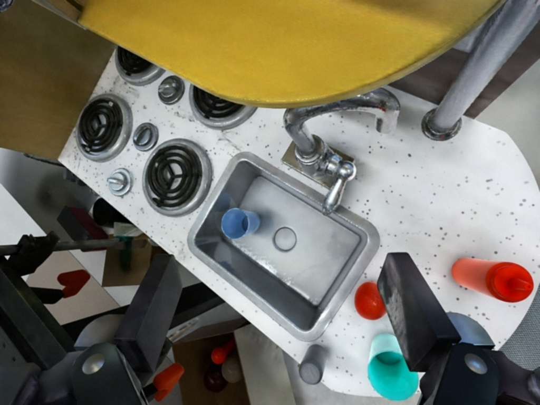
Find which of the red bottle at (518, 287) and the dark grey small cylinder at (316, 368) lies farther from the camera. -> dark grey small cylinder
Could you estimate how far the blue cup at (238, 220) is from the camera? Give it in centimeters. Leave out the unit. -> 47.8
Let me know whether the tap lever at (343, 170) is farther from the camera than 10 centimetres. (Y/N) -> Y.
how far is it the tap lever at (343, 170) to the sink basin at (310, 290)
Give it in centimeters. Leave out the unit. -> 21.4
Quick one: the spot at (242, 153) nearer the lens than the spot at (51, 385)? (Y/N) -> N.
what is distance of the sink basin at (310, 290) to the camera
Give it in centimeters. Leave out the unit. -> 44.3
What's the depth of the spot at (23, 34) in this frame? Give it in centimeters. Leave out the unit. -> 43.1
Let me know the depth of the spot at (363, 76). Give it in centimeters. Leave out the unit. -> 14.0
